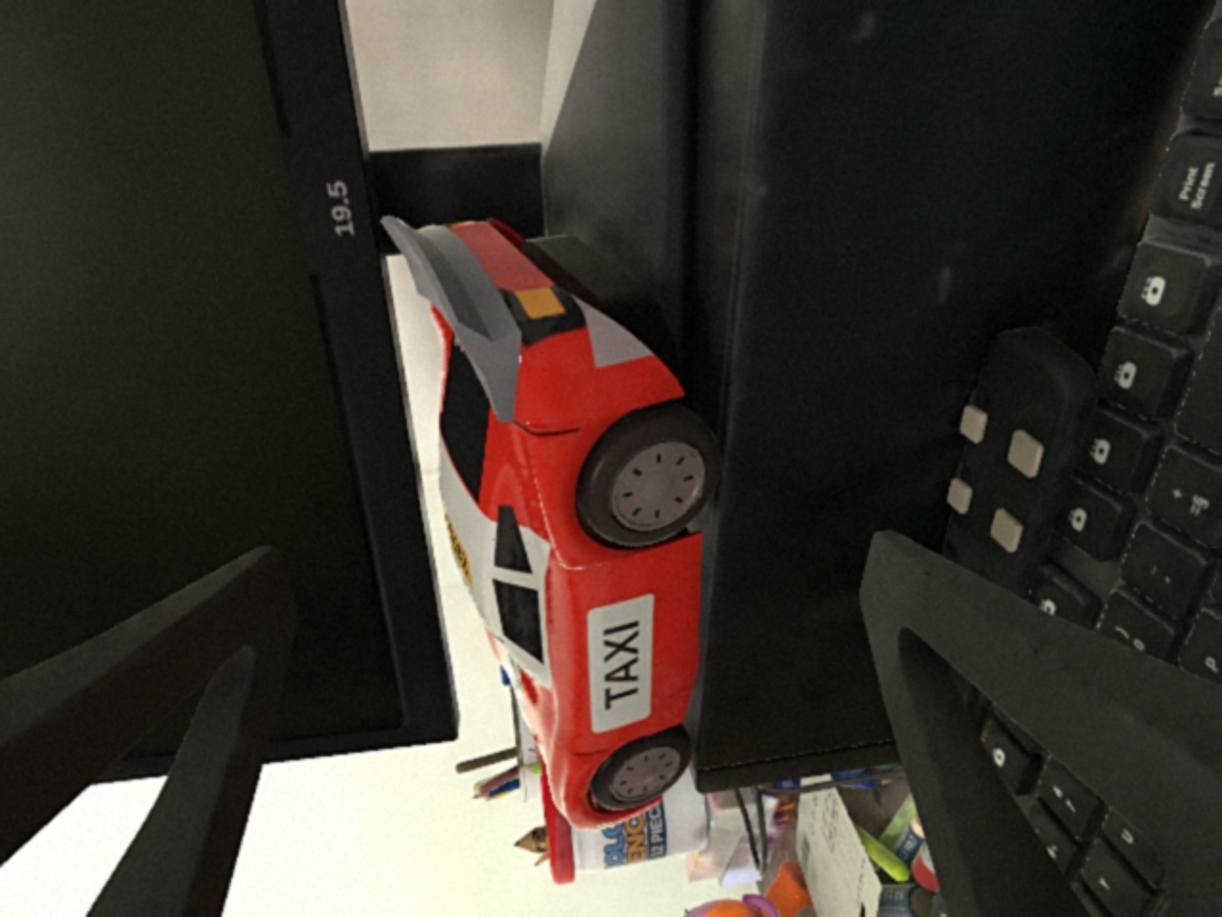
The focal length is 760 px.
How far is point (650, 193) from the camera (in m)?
0.207
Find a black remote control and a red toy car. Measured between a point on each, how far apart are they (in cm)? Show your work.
Black remote control: pixel (1051, 426), depth ≈ 17.8 cm
Red toy car: pixel (554, 503), depth ≈ 18.8 cm
Offset in the image plane ≈ 11.8 cm
Depth offset = 18.8 - 17.8 = 1.0 cm
Distance = sqrt(offset in the image plane^2 + depth offset^2) = sqrt(11.8^2 + 1.0^2) = 11.8 cm
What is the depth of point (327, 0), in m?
0.215
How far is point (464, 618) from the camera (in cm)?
75.8
